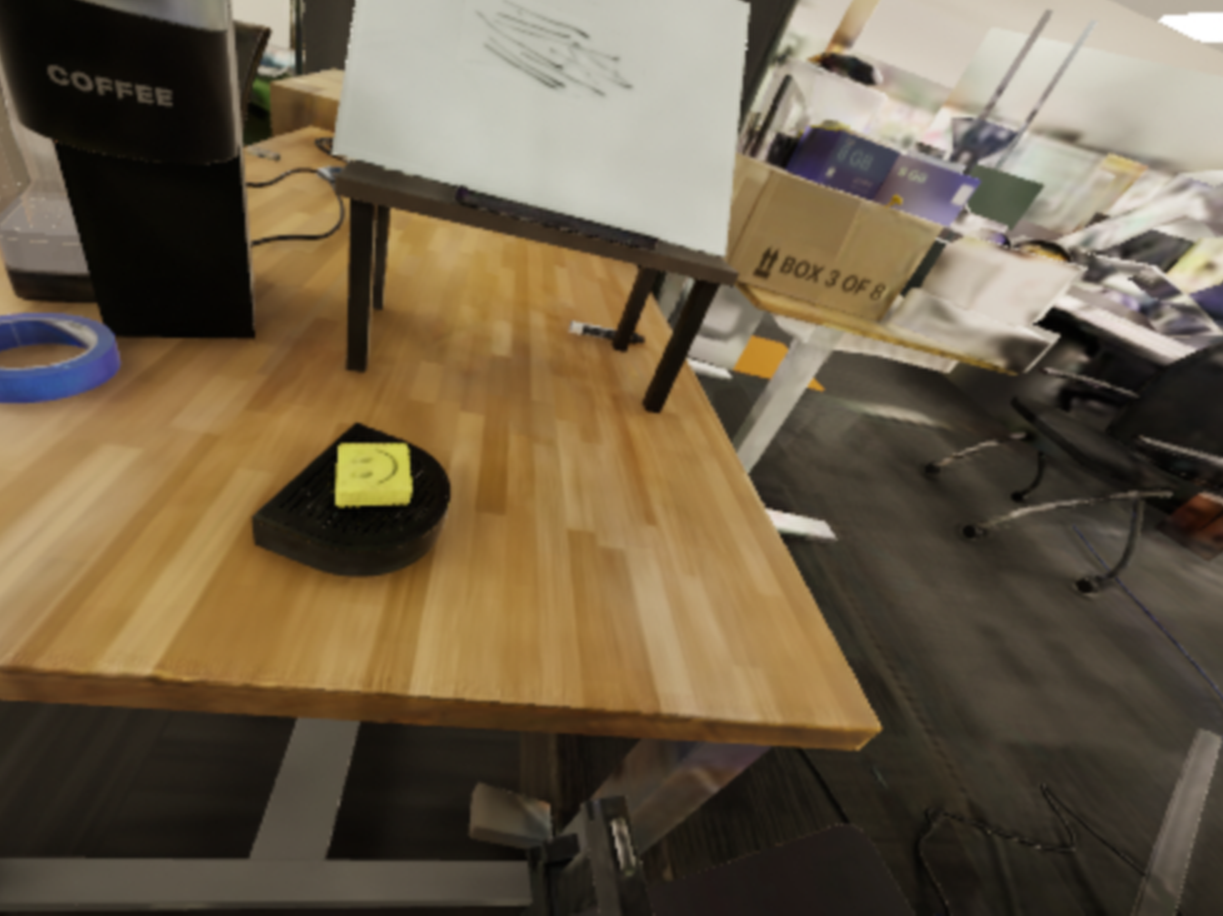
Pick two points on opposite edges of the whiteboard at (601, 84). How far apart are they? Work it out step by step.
Actual size ≈ 39.4 cm
Opposite edges: (353, 22), (737, 118)
Size in the image = √((737 − 353)² + (118 − 22)²) = 396 px
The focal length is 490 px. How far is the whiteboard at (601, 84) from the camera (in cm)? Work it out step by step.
Depth = focal length × actual size / size in the image = 490 × 39.4 / 396 = 48.8 cm
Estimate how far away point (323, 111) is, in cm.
145.3
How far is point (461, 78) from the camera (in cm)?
45.7
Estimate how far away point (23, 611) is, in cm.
27.1
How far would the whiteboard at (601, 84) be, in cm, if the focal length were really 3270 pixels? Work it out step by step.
Depth = focal length × actual size / size in the image = 3270 × 39.4 / 396 = 325.3 cm
